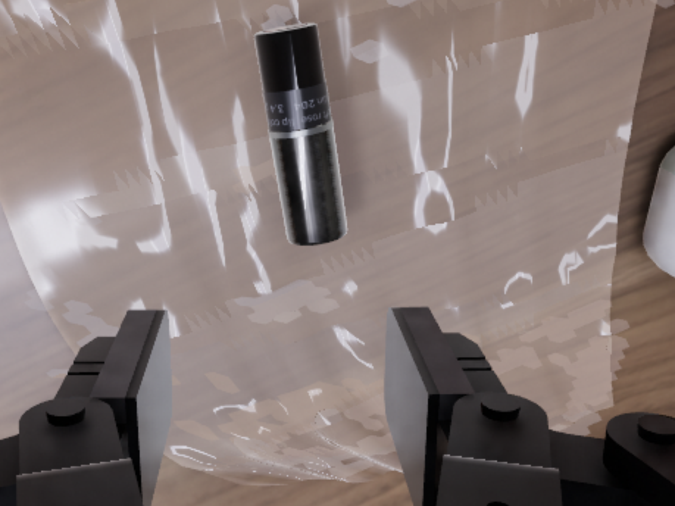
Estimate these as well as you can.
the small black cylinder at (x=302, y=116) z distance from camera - 24.4 cm.
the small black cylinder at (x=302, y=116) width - 1.8 cm.
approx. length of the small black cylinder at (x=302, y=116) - 6.2 cm.
